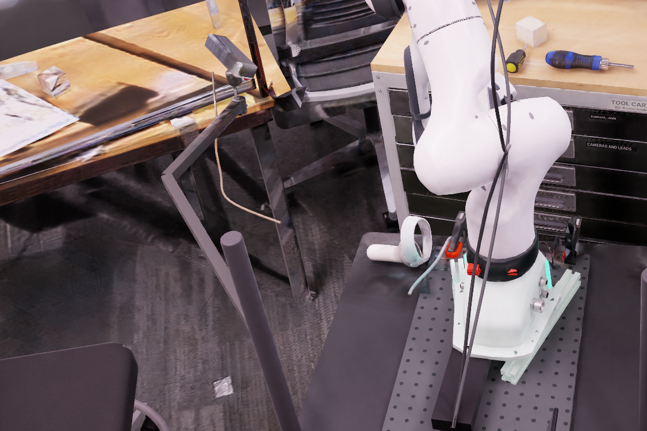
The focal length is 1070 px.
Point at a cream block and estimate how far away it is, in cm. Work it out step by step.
Location: (525, 31)
Opposite edges: (515, 24), (546, 38)
Size in the image = sqrt((546 - 515)^2 + (38 - 24)^2) = 34 px
Physical size ≈ 7.4 cm
Distance = focal length * physical size / size in the image = 1070 * 7.4 / 34 = 232.9 cm
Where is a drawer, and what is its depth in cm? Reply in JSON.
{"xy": [640, 161], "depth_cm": 226.6}
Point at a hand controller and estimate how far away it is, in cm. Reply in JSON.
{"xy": [408, 246], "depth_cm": 199.7}
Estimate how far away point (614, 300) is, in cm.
191.1
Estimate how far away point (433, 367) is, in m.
1.838
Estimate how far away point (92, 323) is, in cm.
315.4
